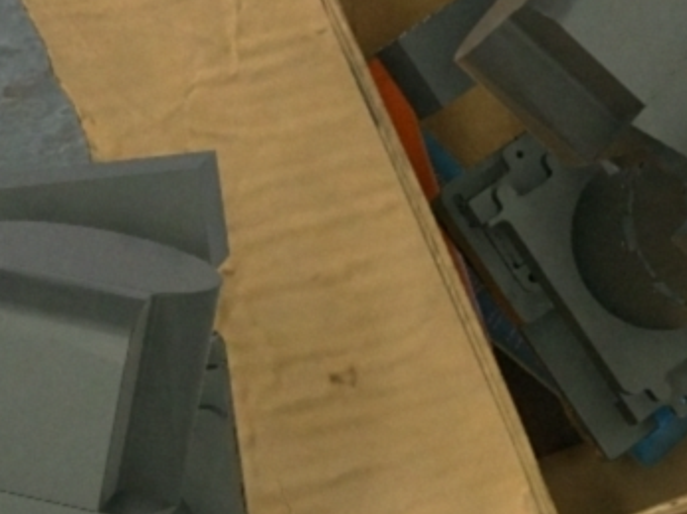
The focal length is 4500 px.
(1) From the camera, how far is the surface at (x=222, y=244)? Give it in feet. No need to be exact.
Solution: 3
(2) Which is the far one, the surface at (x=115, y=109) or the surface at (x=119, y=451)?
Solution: surface at (x=115, y=109)
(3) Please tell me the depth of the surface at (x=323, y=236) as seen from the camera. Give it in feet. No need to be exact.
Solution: 4
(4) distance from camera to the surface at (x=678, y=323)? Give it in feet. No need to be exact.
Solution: 5
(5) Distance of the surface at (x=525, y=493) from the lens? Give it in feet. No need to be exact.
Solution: 4
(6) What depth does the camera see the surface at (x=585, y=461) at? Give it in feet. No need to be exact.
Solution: 5
